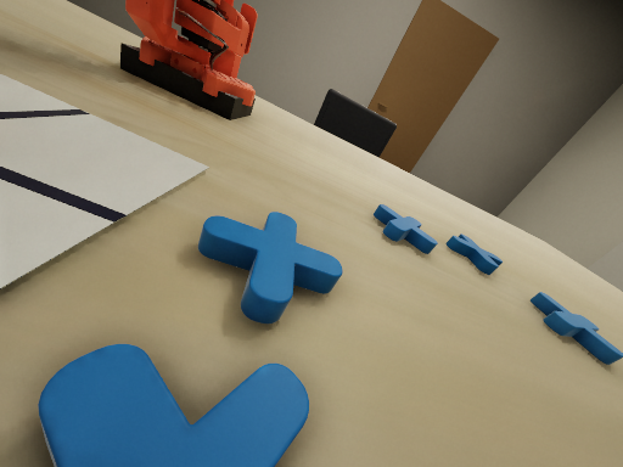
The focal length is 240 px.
From the look of it, the point at (181,311) is 0.06 m from the camera.
Going straight from the point at (449,418) to the blue cross at (298,263) covers 0.06 m.
The blue cross at (298,263) sits 0.07 m from the camera.
